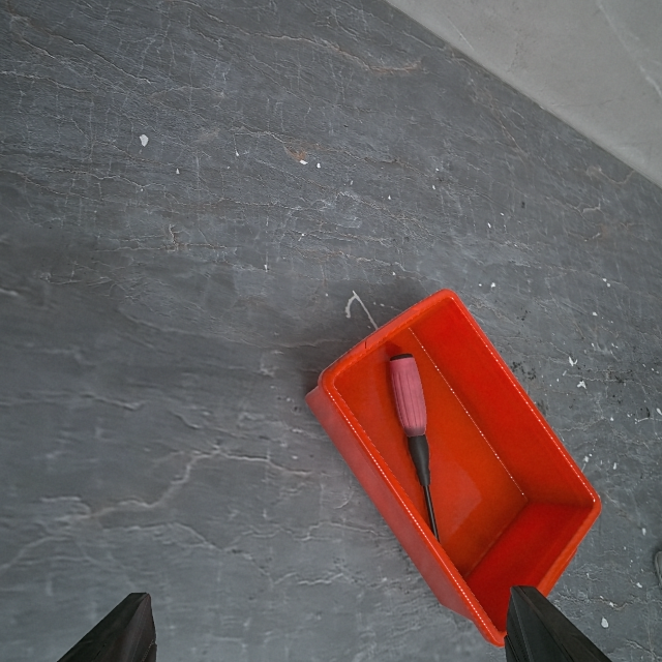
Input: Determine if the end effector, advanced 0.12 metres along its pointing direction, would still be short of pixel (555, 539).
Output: Yes.
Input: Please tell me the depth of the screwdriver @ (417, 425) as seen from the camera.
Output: The picture puts the screwdriver at a depth of 0.329 metres.
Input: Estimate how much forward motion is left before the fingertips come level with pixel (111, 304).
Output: Counting only the direction the gripper points, pixel (111, 304) is ahead of the jaw tips by 0.218 metres.
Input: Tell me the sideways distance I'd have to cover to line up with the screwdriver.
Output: Centering the tool tip on the screwdriver calls for a sideways translation of 0.064 metres to the right.
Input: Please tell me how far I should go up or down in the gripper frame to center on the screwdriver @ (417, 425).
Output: The TCP, moving up or down in the end effector's frame to center on the screwdriver @ (417, 425), needs to go 0.095 metres down.
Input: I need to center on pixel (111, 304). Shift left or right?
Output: To reach pixel (111, 304), the hand has to go left.
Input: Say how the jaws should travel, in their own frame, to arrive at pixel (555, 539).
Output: In the end effector's own frame, reaching pixel (555, 539) takes a move of 0.157 metres to the right, 0.159 metres down and 0.175 metres forward.
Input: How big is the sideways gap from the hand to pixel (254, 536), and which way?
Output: To line the gripper up with pixel (254, 536), it needs to move 0.050 metres to the left.
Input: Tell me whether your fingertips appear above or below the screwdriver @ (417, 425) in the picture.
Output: The fingertips appear below the screwdriver @ (417, 425) in the picture.
